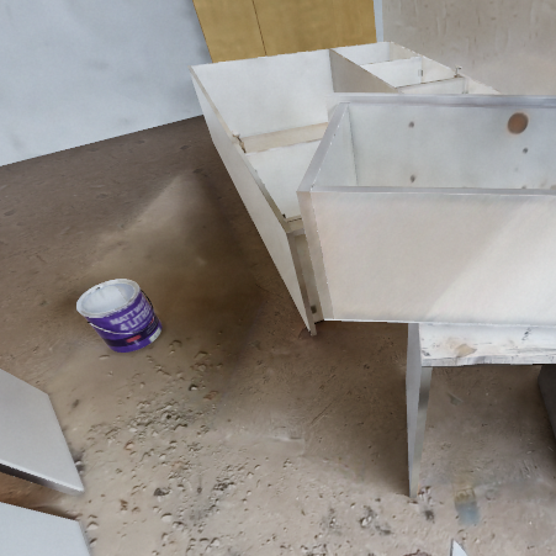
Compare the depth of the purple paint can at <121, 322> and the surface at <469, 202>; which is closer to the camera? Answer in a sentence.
The surface at <469, 202> is nearer.

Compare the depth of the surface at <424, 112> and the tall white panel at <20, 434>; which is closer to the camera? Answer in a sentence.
The surface at <424, 112> is nearer.

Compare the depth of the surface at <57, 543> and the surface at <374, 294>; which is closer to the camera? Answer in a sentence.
The surface at <374, 294> is nearer.

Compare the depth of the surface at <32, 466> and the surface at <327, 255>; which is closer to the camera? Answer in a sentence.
The surface at <327, 255> is nearer.

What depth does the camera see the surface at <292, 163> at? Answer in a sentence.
I'd say 167.6 centimeters.

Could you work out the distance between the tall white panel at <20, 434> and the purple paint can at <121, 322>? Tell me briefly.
41.3 centimeters or so.

